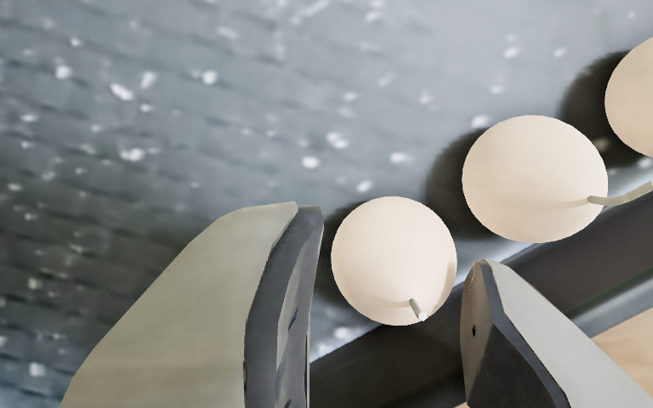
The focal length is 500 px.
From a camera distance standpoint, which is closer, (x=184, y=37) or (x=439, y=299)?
(x=439, y=299)

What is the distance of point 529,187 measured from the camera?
81 mm

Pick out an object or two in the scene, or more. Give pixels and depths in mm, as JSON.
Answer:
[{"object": "peach candle", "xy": [538, 163], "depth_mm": 81}]

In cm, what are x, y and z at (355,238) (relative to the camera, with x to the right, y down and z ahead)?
(0.5, 0.6, 9.1)

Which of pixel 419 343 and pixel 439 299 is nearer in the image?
pixel 439 299

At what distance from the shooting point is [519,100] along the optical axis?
107 mm

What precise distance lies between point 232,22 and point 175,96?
0.020m

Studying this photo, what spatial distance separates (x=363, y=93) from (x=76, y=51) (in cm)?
6.1

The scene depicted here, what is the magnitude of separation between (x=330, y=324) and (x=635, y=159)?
77 mm

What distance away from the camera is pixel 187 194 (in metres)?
0.111

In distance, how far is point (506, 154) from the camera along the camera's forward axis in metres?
0.087

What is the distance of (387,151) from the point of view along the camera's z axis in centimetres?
10.9

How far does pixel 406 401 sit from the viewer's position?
9.7 centimetres

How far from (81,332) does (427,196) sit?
8.6 cm

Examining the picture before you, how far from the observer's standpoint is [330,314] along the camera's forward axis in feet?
0.380

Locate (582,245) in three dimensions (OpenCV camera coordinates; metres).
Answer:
(0.055, 0.009, 0.107)

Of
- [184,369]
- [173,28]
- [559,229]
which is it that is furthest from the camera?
[173,28]

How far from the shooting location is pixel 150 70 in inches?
4.17
